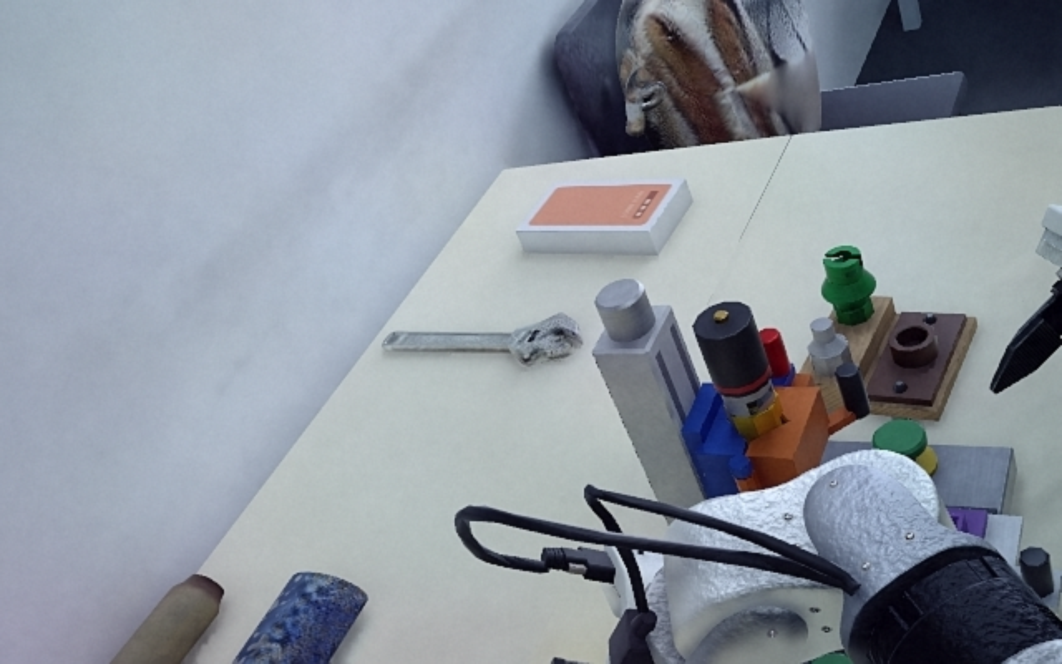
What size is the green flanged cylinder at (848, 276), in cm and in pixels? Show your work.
True size ≈ 6.6 cm
Endpoints: (846, 324), (851, 245)
Size in pixels = √((851 - 846)² + (324 - 245)²) = 79 px
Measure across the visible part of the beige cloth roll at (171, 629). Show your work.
True size ≈ 4.9 cm
Endpoints: (151, 612), (193, 647)
Size in pixels = √((193 - 151)² + (647 - 612)²) = 55 px
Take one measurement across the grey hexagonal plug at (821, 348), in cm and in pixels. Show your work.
True size ≈ 3.0 cm
Endpoints: (808, 353), (846, 340)
Size in pixels = √((846 - 808)² + (353 - 340)²) = 40 px
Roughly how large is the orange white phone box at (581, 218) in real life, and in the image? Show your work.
True size ≈ 18.8 cm
Endpoints: (523, 220), (683, 216)
Size in pixels = √((683 - 523)² + (220 - 216)²) = 160 px
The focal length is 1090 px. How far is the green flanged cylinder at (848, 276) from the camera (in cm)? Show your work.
Distance = focal length × true size / size in pixels = 1090 × 6.6 / 79 = 91.1 cm
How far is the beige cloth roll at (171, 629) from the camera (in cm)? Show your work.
Distance = focal length × true size / size in pixels = 1090 × 4.9 / 55 = 97.1 cm
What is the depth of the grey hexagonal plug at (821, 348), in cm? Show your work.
Distance = focal length × true size / size in pixels = 1090 × 3.0 / 40 = 81.8 cm
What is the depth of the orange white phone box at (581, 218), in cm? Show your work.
Distance = focal length × true size / size in pixels = 1090 × 18.8 / 160 = 128.1 cm
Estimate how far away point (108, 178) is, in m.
0.96
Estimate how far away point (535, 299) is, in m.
1.17
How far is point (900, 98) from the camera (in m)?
1.82
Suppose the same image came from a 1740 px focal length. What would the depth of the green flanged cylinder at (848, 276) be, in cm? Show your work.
Distance = focal length × true size / size in pixels = 1740 × 6.6 / 79 = 145.4 cm
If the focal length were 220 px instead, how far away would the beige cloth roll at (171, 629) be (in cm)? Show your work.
Distance = focal length × true size / size in pixels = 220 × 4.9 / 55 = 19.6 cm
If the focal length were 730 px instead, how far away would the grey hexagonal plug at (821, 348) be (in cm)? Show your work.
Distance = focal length × true size / size in pixels = 730 × 3.0 / 40 = 54.8 cm
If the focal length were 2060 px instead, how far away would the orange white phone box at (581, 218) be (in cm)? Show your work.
Distance = focal length × true size / size in pixels = 2060 × 18.8 / 160 = 242.1 cm
